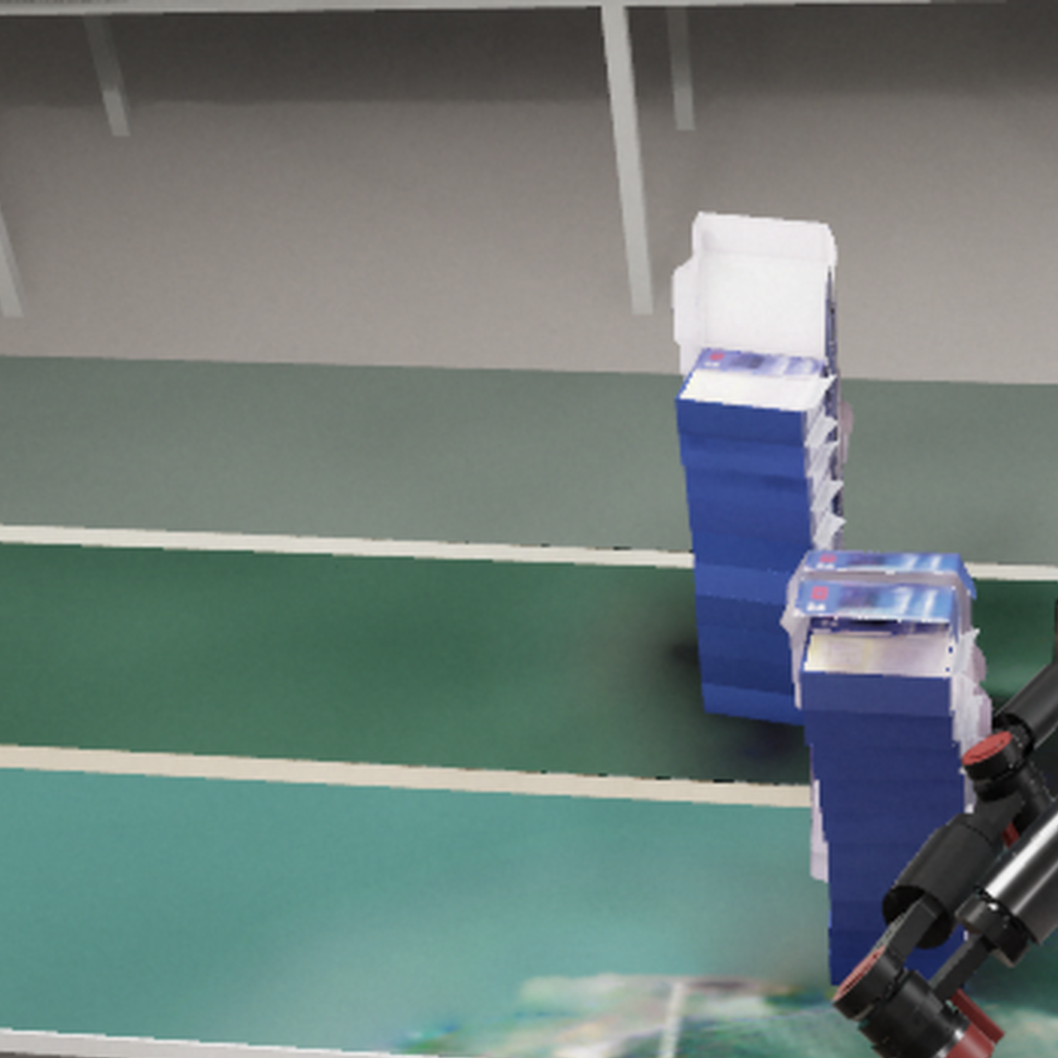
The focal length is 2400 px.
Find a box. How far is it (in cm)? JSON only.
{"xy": [856, 802], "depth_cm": 221.1}
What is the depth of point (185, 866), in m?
2.580
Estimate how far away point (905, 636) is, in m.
2.143
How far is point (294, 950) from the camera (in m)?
2.477
